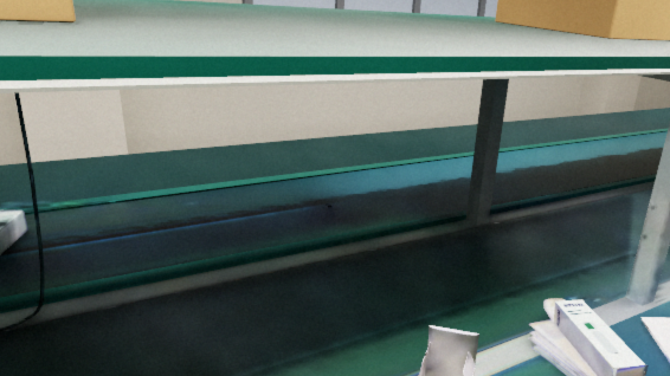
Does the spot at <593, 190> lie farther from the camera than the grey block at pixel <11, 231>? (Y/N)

Y

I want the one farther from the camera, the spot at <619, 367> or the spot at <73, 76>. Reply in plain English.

My answer is the spot at <619, 367>.

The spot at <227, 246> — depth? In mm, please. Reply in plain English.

Estimated at 1160mm.

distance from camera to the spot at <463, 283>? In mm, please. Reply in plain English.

Around 1051mm.

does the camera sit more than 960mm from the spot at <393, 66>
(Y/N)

N

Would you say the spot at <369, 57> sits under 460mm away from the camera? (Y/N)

N

